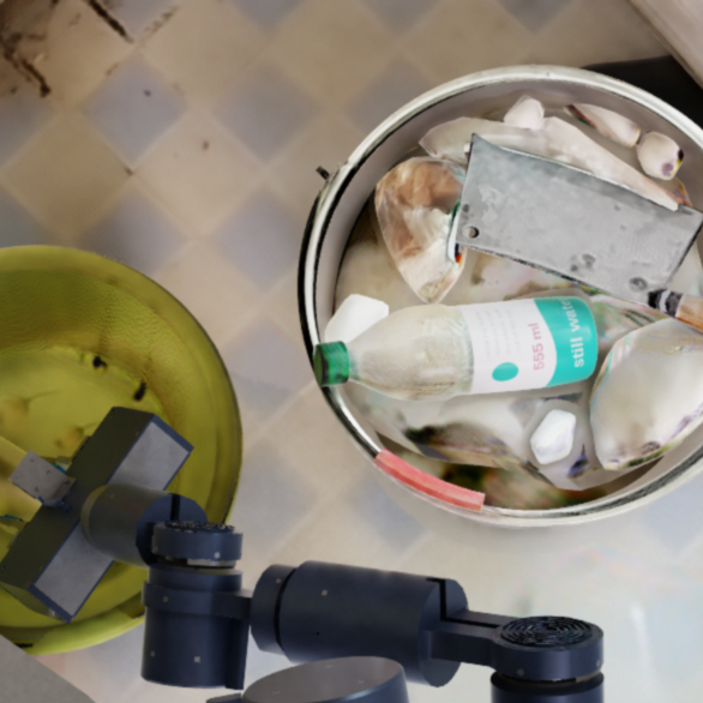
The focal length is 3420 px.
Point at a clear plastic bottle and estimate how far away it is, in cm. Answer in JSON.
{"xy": [440, 344], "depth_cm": 234.5}
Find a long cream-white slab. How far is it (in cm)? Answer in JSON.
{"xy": [539, 143], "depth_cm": 242.2}
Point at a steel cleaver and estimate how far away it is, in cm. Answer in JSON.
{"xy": [548, 232], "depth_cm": 238.1}
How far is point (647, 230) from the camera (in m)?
2.39
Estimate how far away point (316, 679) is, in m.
1.94
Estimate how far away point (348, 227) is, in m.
2.46
